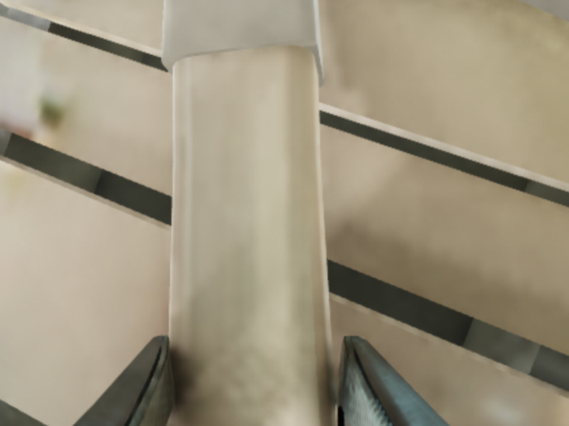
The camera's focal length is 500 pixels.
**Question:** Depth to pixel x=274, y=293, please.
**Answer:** ~9 centimetres

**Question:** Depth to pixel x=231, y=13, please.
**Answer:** ~10 centimetres

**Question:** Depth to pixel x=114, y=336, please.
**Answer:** ~15 centimetres

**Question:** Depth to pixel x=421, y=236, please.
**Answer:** ~15 centimetres

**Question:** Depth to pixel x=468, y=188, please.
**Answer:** ~14 centimetres

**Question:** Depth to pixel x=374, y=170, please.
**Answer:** ~15 centimetres

